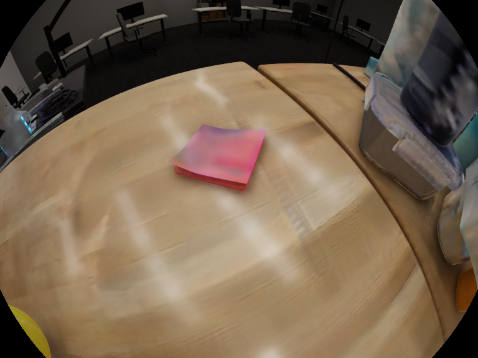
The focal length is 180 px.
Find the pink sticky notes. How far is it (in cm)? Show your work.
Position in the image: (222, 168)
Edge pixels: (186, 143), (256, 161)
Size in pixels = sqrt((256 - 186)**2 + (161 - 143)**2) = 72 px
Real size ~ 6.3 cm
Depth = focal length * real size / size in pixels = 180 * 6.3 / 72 = 15.8 cm
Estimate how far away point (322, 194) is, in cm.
14.6
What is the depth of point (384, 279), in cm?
10.5
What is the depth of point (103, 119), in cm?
18.7
